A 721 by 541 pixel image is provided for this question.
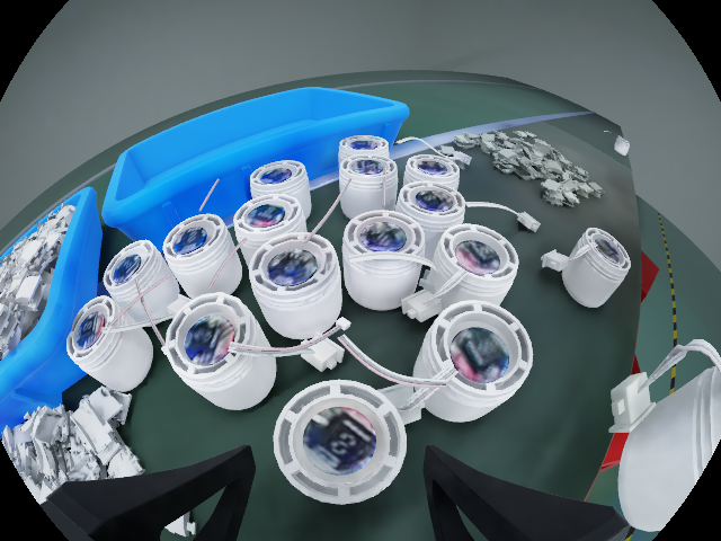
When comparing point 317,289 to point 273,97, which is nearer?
point 317,289

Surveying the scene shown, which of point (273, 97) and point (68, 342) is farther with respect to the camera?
point (273, 97)

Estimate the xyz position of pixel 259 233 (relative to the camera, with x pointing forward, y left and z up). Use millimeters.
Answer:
(169, 65, 24)

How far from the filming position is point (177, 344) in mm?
114

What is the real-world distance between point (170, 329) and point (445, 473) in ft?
0.46

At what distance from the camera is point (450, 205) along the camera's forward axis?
0.19m

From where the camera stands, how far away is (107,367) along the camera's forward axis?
4.39 inches

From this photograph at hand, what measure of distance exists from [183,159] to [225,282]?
34.1 cm

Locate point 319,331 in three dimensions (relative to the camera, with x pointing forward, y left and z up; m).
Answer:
(0.168, 0.026, -0.038)

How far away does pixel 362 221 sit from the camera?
7.23 inches

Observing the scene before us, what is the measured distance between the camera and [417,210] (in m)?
0.18

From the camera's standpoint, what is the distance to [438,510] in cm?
6.4

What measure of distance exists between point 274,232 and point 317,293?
0.06m

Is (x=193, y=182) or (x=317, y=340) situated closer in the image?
(x=317, y=340)

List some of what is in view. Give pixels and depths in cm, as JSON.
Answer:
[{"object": "white cylinder housing", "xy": [334, 417], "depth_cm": 9.7}]

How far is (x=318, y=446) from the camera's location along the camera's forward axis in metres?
0.09

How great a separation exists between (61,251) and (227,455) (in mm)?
232

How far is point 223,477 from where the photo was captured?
6.3 centimetres
